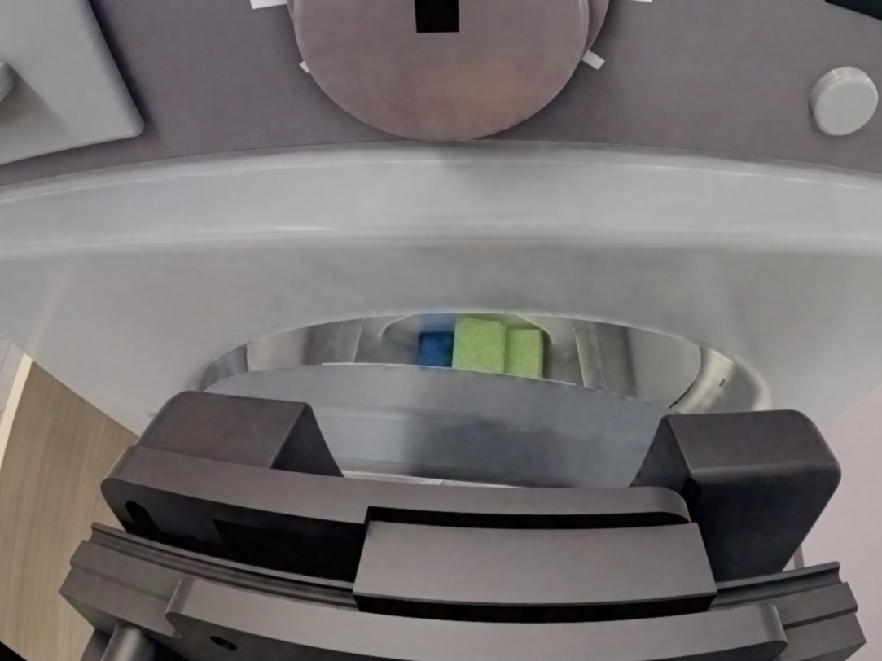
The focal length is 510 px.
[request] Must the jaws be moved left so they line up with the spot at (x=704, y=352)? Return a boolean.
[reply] false
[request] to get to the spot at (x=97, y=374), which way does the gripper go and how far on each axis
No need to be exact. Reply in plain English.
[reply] Should be 6 inches to the left, 1 inch up and 0 inches forward.
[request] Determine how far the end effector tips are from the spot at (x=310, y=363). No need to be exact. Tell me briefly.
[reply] 7 inches, roughly.
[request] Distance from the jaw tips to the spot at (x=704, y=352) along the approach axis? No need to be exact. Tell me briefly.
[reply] 3 inches.
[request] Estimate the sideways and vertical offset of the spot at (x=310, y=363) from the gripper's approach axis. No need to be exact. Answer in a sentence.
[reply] To line the gripper up with the spot at (x=310, y=363) in its own frame, it should move 5 inches to the left and 2 inches down.
